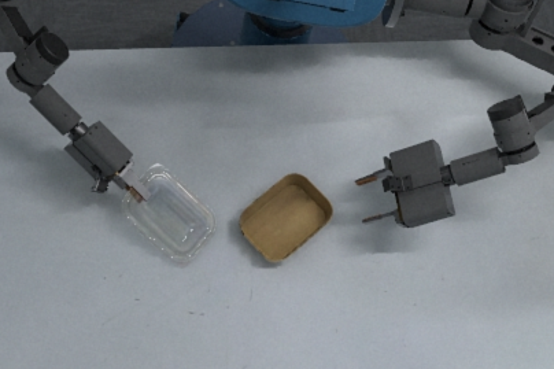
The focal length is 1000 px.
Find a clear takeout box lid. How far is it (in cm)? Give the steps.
Location: (181, 235)
Endpoints: (147, 239), (191, 189)
Size in the image = sqrt((191 - 147)**2 + (239 - 189)**2) = 67 px
Actual size ~ 12.5 cm
Depth = focal length * actual size / size in the image = 1000 * 12.5 / 67 = 186.6 cm
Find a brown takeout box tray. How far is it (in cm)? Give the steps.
Location: (294, 207)
Endpoints: (253, 245), (318, 188)
Size in the image = sqrt((318 - 253)**2 + (245 - 188)**2) = 86 px
Actual size ~ 16.1 cm
Depth = focal length * actual size / size in the image = 1000 * 16.1 / 86 = 187.2 cm
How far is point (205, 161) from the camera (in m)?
1.895
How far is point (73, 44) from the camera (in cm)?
286.5
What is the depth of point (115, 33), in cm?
289.8
